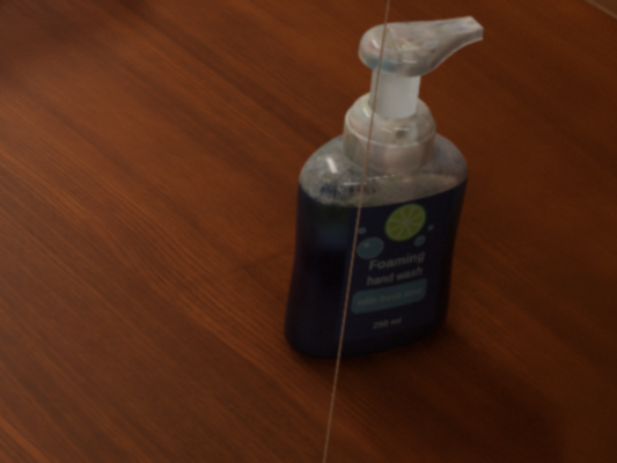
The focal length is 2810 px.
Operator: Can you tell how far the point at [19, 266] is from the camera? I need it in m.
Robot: 1.37m.
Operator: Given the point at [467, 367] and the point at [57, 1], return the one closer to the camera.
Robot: The point at [467, 367].
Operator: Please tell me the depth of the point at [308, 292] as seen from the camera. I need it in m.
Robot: 1.30m.
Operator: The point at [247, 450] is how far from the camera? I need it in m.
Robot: 1.27m.
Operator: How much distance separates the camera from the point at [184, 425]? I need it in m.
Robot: 1.28m.
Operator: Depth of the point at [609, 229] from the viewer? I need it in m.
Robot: 1.44m.
